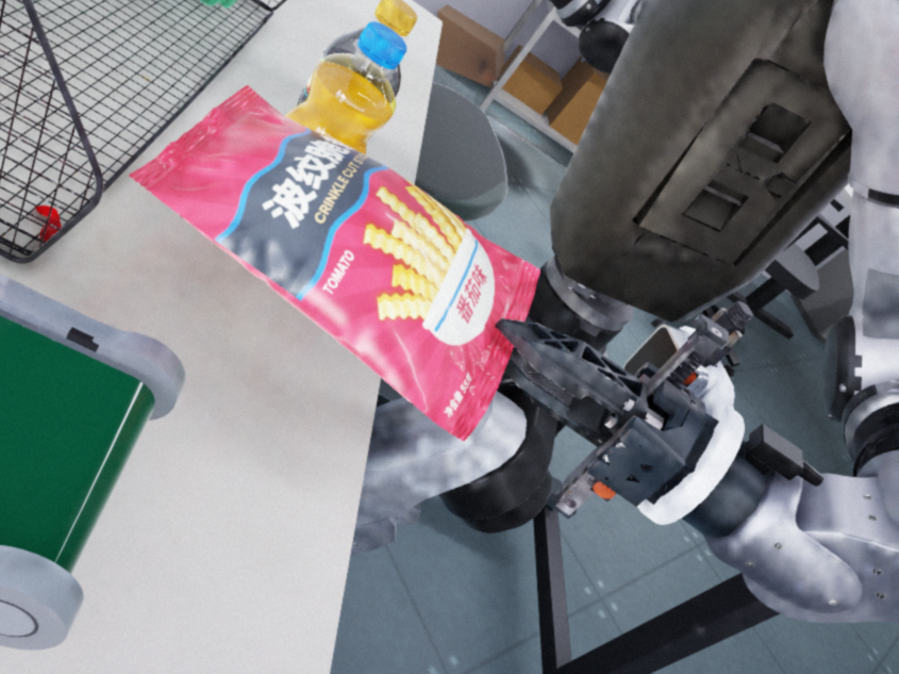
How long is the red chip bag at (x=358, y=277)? 0.196 meters.
